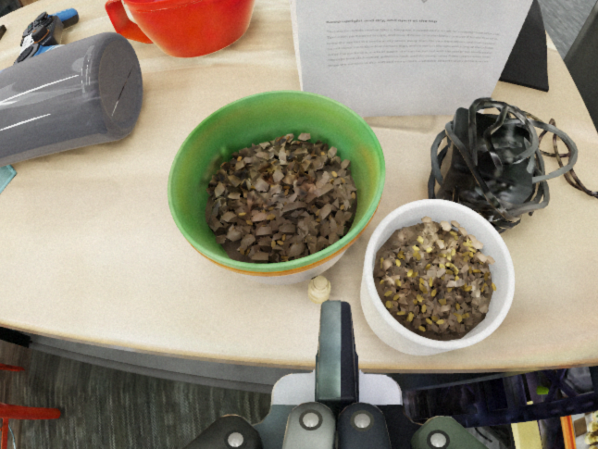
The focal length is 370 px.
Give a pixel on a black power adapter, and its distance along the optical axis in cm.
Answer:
[488, 146], 20.0 cm

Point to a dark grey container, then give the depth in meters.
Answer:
(105, 79), 0.249 meters

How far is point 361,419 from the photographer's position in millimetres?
78

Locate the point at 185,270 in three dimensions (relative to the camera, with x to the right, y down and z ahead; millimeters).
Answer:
(-77, 30, 240)

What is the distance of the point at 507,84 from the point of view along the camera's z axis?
0.31m

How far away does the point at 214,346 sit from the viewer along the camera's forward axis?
21.6 centimetres

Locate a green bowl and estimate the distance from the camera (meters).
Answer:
(220,135), 0.230 meters

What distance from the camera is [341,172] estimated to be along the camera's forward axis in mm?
230

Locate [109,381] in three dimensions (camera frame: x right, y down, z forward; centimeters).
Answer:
(-69.1, 53.5, 111.7)

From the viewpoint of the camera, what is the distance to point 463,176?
211 millimetres

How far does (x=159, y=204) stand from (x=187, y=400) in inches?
41.09

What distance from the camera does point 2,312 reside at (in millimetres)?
235

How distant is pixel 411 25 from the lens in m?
0.21

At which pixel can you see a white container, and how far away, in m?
(402, 214), 0.189 m

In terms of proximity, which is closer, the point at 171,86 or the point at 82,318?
the point at 82,318

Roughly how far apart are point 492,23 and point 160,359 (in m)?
1.27

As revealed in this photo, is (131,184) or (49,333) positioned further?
(131,184)

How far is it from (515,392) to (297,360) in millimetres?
650

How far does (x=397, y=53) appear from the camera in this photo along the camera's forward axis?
0.23m

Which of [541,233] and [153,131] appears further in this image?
[153,131]

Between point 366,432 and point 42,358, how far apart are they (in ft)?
5.16
